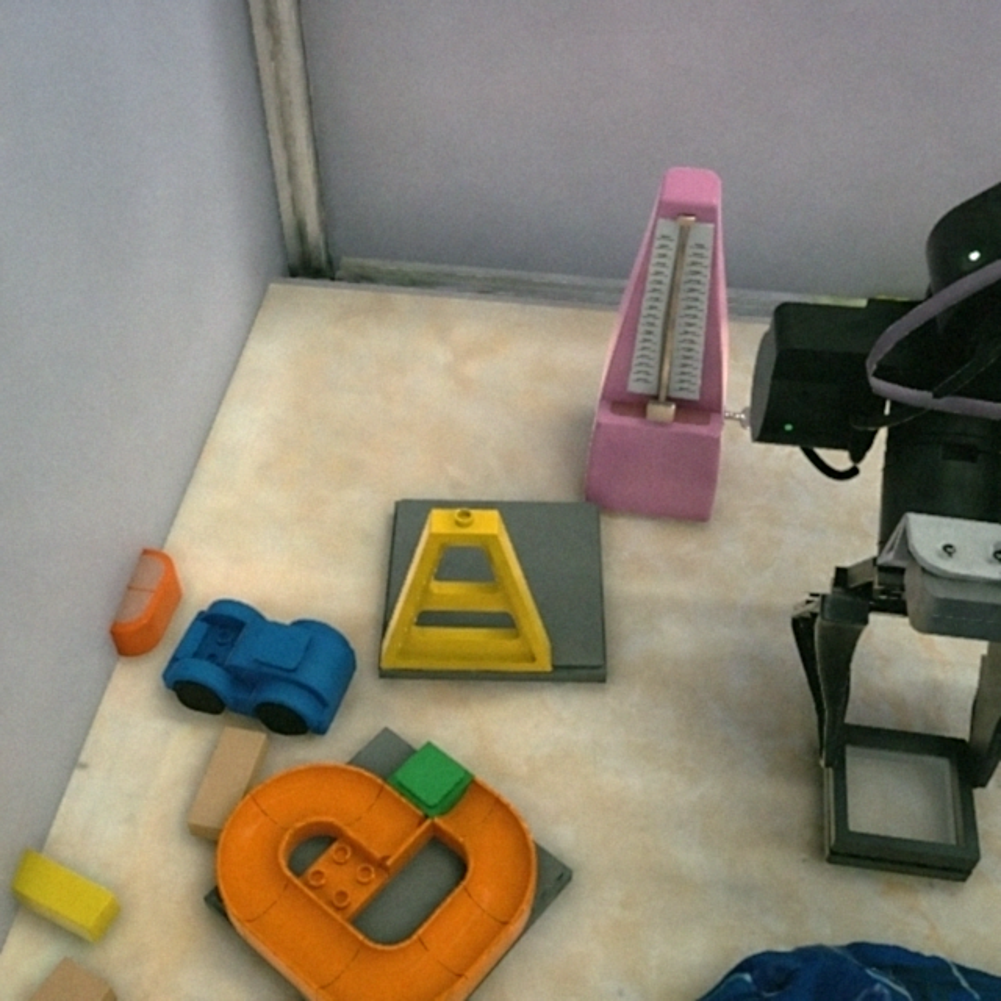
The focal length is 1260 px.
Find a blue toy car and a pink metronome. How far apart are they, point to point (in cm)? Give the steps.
Blue toy car: pixel (230, 634), depth ≈ 69.8 cm
Pink metronome: pixel (657, 393), depth ≈ 75.3 cm
Offset across the image ≈ 28.0 cm
Depth offset = 75.3 - 69.8 = 5.5 cm
Straight-line distance = sqrt(offset across the image^2 + depth offset^2) = sqrt(28.0^2 + 5.5^2) = 28.5 cm
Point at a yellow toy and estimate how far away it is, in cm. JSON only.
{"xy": [518, 642], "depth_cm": 68.5}
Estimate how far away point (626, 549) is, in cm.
77.2
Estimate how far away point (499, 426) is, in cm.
84.5
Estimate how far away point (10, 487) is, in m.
0.566
